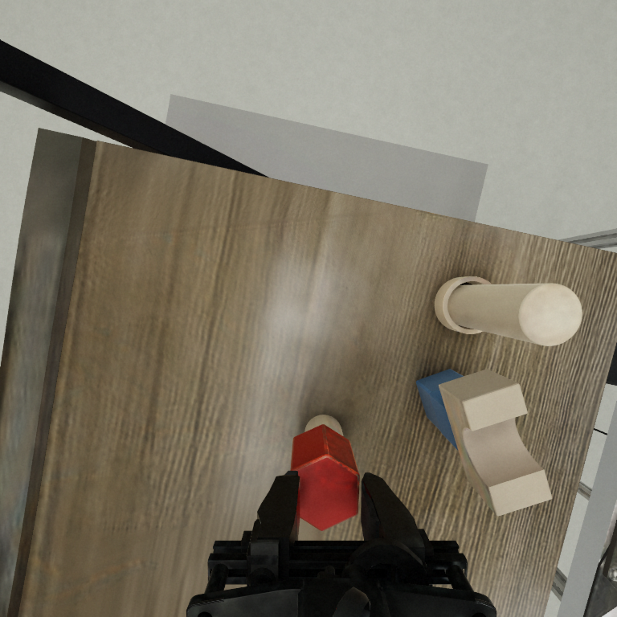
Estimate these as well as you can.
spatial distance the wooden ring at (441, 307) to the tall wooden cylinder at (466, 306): 2.7 cm.
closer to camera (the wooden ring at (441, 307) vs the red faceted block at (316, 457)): The red faceted block.
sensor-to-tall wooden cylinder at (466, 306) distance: 19.6 cm.
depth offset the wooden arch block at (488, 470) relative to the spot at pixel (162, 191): -6.6 cm.
